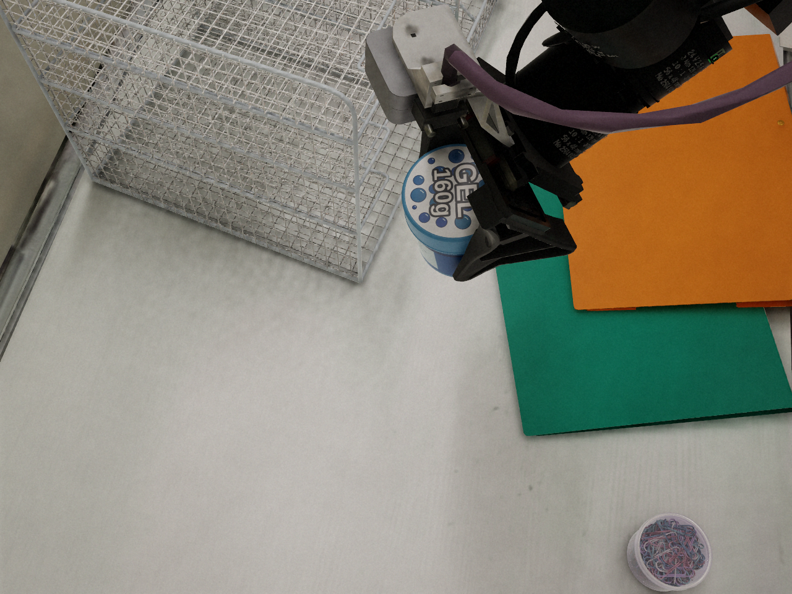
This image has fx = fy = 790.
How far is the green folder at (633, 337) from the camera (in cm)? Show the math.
True size: about 23.5 cm
Edge pixels: (509, 349), (769, 325)
Size in pixels = sqrt((769 - 509)^2 + (349 - 325)^2) = 261 px
Distance from the camera = focal length * true size / size in pixels = 790 * 23.5 / 261 = 71.1 cm
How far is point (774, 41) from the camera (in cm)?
87.6
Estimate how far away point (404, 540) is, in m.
0.643
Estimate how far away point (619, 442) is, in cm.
67.7
